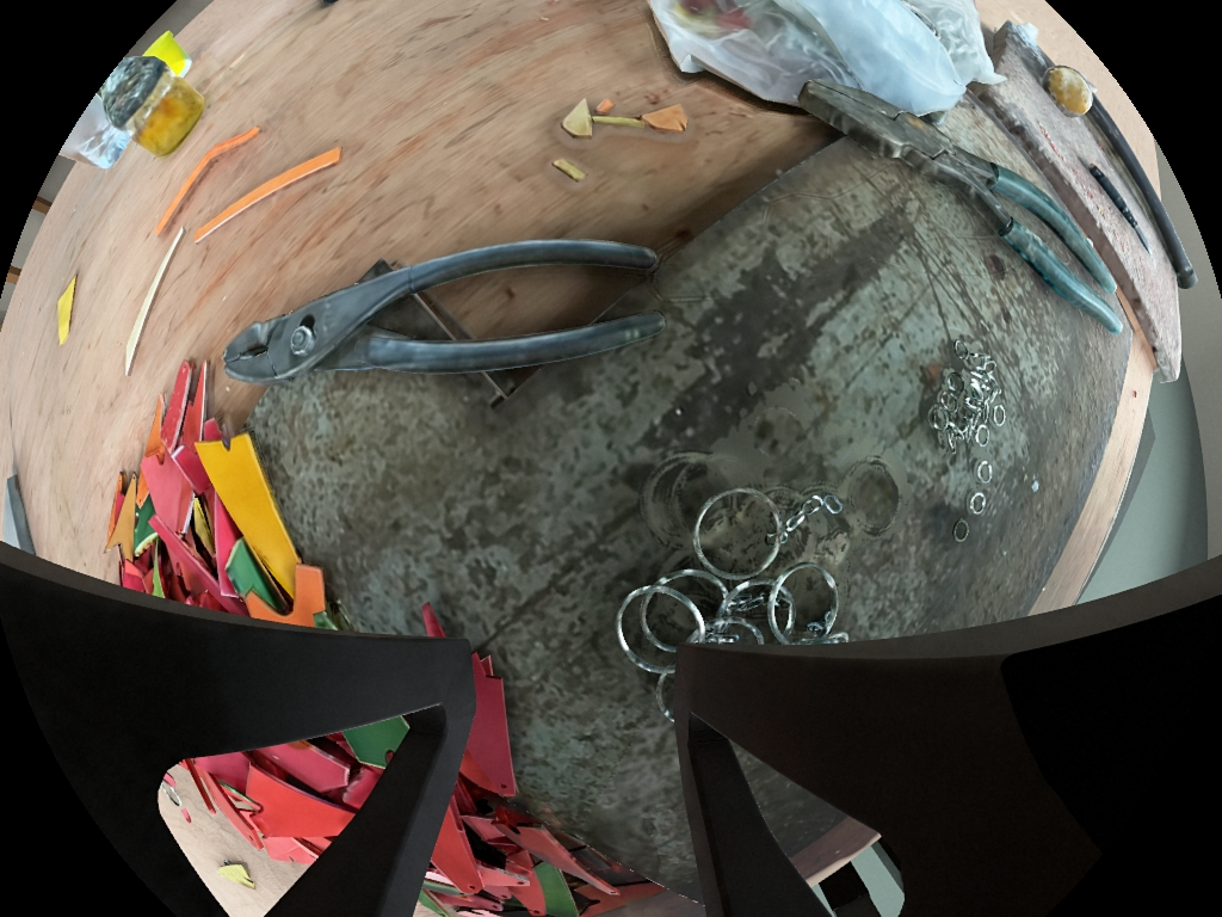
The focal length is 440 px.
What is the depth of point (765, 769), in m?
0.12
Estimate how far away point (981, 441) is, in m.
0.12
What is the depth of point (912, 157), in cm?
11.8
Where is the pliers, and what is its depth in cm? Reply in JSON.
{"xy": [866, 121], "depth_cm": 11.4}
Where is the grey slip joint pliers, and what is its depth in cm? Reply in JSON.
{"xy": [323, 326], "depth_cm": 11.7}
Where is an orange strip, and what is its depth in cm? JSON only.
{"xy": [234, 209], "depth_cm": 14.1}
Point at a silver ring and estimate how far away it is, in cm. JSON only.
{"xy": [769, 504], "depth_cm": 12.0}
